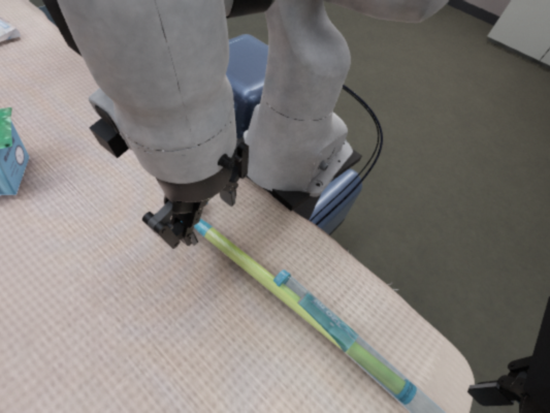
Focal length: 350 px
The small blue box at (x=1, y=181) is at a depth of 465mm.
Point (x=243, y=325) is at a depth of 445mm.
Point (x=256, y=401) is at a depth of 395mm.
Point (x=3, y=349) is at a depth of 374mm.
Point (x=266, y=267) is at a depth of 502mm.
